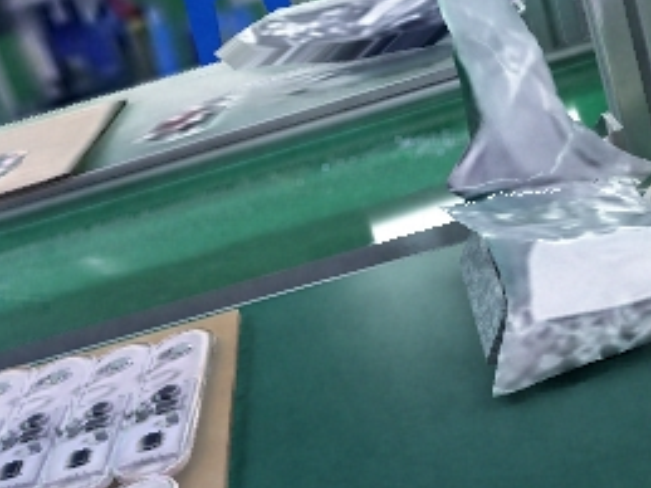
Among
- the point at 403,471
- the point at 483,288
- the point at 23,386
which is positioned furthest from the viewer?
the point at 23,386

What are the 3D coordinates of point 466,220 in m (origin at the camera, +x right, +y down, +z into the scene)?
(0.072, -0.012, 0.672)

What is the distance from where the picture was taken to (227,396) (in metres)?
0.648

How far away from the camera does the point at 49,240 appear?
3.446 feet

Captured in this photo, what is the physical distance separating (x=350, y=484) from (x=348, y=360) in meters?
0.110

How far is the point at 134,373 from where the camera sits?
2.249 feet

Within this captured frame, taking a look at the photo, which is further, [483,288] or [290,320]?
[290,320]

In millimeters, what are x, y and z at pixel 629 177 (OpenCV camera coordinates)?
(165, -36, 706)

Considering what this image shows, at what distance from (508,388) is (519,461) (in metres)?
0.048

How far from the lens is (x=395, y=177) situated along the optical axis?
0.936 meters

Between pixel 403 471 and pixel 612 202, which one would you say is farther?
pixel 612 202

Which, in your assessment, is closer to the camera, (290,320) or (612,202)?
(612,202)

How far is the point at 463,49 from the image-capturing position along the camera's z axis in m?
0.696

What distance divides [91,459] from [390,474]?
146 millimetres

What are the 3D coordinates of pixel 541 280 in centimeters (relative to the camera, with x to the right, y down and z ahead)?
(9.9, 1.7, 60.1)

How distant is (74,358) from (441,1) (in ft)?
0.916

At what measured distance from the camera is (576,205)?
0.674m

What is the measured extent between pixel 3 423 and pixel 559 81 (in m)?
0.545

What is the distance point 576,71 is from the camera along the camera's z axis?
1.045m

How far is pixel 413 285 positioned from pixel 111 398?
6.71 inches

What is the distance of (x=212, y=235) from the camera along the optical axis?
94.0 centimetres

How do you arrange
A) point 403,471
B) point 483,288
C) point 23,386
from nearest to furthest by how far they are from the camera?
point 403,471, point 483,288, point 23,386

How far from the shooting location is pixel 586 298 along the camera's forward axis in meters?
0.590
